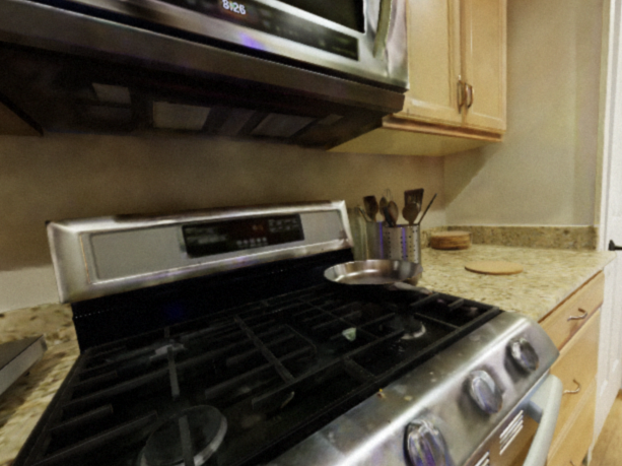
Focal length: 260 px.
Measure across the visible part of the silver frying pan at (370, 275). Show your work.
Actual size ≈ 22.9 cm
Edge pixels: (327, 283), (419, 276)
Size in pixels = √((419 − 327)² + (283 − 276)²) = 92 px
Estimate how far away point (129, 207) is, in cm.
67.1
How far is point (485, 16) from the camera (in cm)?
95.1
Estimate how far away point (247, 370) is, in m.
0.47
